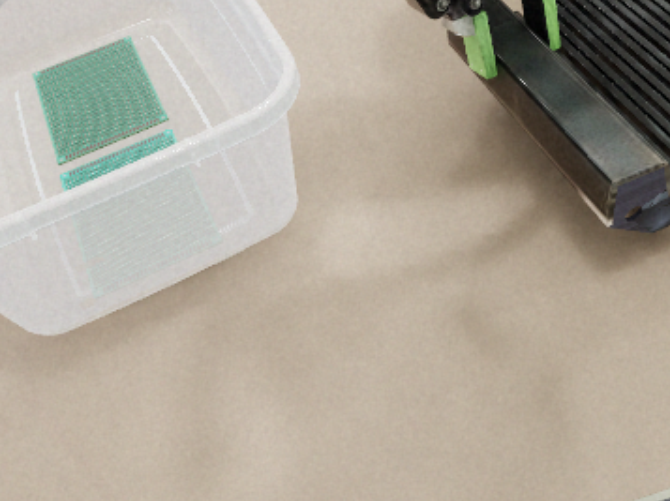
From the lens, the green circuit board located at (x=79, y=106) is about 55.8 centimeters away.
From the lens, pixel (x=171, y=351) is about 40.6 centimeters away.
From the lens, pixel (x=456, y=130) is about 47.2 centimeters away.
From the lens, pixel (x=648, y=325) is about 35.4 centimeters away.
From the lens, pixel (x=100, y=92) is about 56.4 centimeters away.
From the lens, pixel (x=14, y=342) is about 43.4 centimeters away.
Pixel (x=303, y=94) lies at roughly 52.7 centimeters from the camera.
From pixel (x=303, y=94) to the green circuit board located at (x=79, y=106) it is 16.6 centimeters.
